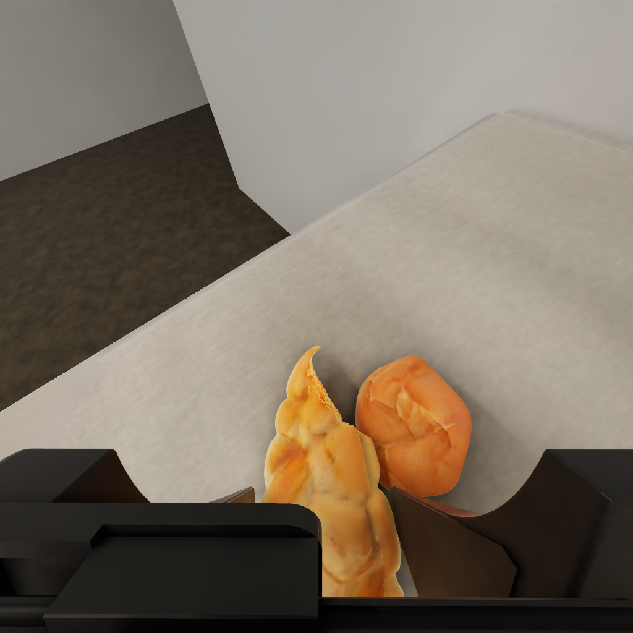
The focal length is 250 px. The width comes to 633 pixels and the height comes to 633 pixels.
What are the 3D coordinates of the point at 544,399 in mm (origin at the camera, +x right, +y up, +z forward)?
(164, -60, 180)

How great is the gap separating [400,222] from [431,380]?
19.8 cm

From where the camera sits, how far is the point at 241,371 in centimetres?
20.6

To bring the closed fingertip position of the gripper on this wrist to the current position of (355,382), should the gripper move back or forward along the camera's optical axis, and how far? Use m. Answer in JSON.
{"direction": "forward", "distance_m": 0.057}

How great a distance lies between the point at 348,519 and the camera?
0.12 metres

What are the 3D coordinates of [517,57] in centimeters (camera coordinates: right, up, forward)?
(28.8, 37.1, 35.9)

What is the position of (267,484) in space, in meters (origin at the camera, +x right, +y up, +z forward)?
(-0.028, -0.099, 0.146)

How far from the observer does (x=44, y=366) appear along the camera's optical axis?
1112 mm

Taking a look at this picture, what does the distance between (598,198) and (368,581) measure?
42.0cm

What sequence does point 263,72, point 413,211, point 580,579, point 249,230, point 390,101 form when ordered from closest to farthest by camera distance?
point 580,579 < point 413,211 < point 390,101 < point 263,72 < point 249,230

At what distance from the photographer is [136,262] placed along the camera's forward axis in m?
1.40

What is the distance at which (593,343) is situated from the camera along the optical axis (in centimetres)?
19.8

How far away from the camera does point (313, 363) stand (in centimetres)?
20.5

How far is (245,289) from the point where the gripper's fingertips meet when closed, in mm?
182

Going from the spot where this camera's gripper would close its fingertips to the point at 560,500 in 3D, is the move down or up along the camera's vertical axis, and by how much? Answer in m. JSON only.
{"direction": "up", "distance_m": 0.065}

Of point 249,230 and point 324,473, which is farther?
point 249,230

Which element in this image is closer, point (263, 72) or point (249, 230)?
point (263, 72)

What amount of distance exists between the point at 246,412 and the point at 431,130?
0.62 meters

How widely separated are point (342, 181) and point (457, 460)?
859 millimetres

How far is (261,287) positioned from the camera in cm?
24.8

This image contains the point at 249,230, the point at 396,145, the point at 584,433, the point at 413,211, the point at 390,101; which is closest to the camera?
the point at 584,433

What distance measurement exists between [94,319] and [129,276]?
275 mm

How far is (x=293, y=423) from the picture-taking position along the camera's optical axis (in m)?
0.15

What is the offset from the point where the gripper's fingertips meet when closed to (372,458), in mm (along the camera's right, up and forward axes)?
(29, 17, 5)

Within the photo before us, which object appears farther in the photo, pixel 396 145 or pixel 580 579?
pixel 396 145

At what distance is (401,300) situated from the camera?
0.754 ft

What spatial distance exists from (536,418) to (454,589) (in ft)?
0.49
